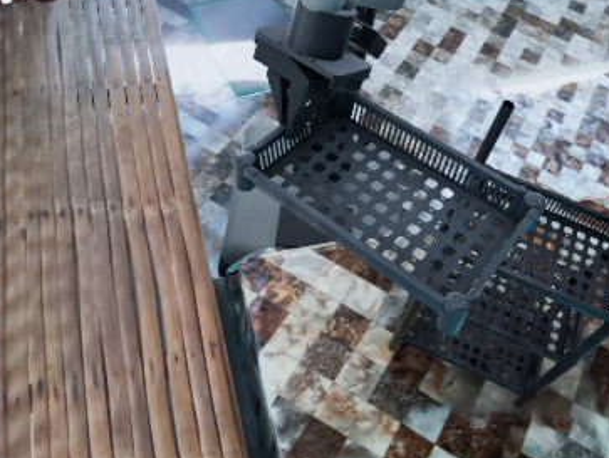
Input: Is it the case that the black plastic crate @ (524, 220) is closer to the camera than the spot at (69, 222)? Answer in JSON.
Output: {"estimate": true}
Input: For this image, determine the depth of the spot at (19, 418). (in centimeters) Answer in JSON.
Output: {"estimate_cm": 102.5}
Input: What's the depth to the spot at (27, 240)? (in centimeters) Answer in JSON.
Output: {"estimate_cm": 118.0}
